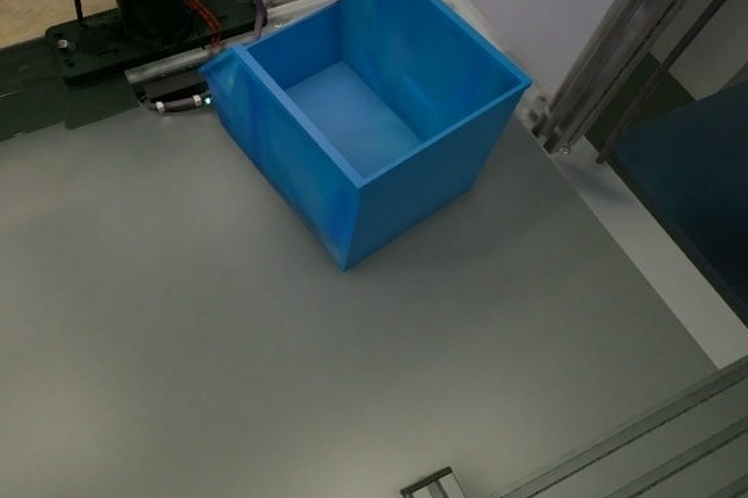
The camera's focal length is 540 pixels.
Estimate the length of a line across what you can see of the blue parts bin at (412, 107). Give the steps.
Real size ≈ 18.1 cm
Edge pixels: (268, 183), (466, 20)
Apparent size = √((466 - 268)² + (183 - 20)²) = 256 px
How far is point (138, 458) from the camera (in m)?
0.36
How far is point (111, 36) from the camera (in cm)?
49.5
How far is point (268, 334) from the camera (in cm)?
39.7
